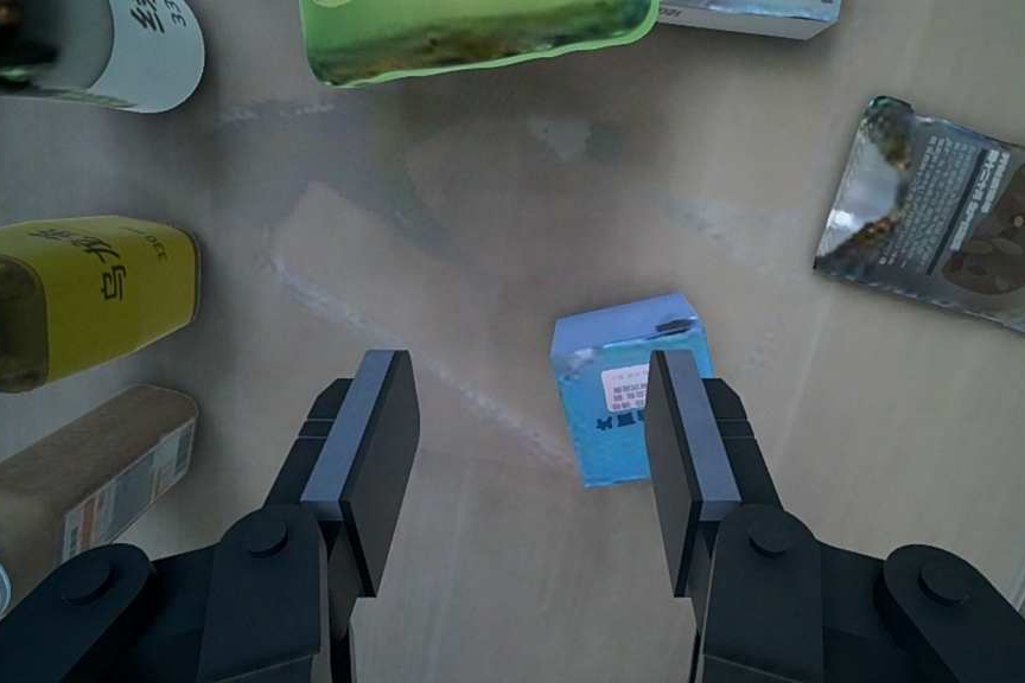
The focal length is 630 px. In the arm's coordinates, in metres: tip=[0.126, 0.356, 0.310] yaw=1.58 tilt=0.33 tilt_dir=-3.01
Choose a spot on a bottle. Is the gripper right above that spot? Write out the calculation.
Bottle: pixel (76, 269)
Where the gripper would land: (567, 237)
Offset right in the image ≈ -0.208 m
Offset up in the image ≈ -0.002 m
Image right, in the arm's axes = (cos(yaw), sin(yaw)) = (cos(1.58), sin(1.58)) = (-0.009, 1.000)
Image up, in the arm's axes = (-sin(yaw), cos(yaw)) = (-1.000, -0.009)
Move = offset right * image right + offset up * image up = -0.208 * (-0.009, 1.000) + (-0.002) * (-1.000, -0.009) = (0.004, -0.208) m
Goal = tip + move = (0.126, 0.356) + (0.004, -0.208) = (0.130, 0.148) m
Length of the move = sqrt(0.004^2 + (-0.208)^2) = 0.208 m
Lined up (within 0.02 m)? 0.208 >= 0.02, so no
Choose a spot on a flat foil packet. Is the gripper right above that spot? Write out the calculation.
Flat foil packet: pixel (908, 176)
Where the gripper would land: (567, 237)
Offset right in the image ≈ 0.172 m
Offset up in the image ≈ 0.033 m
Image right, in the arm's axes = (cos(yaw), sin(yaw)) = (cos(1.58), sin(1.58)) = (-0.009, 1.000)
Image up, in the arm's axes = (-sin(yaw), cos(yaw)) = (-1.000, -0.009)
Move = offset right * image right + offset up * image up = 0.172 * (-0.009, 1.000) + 0.033 * (-1.000, -0.009) = (-0.035, 0.172) m
Goal = tip + move = (0.126, 0.356) + (-0.035, 0.172) = (0.091, 0.528) m
Length of the move = sqrt((-0.035)^2 + 0.172^2) = 0.176 m
Lined up (within 0.02 m)? 0.176 >= 0.02, so no
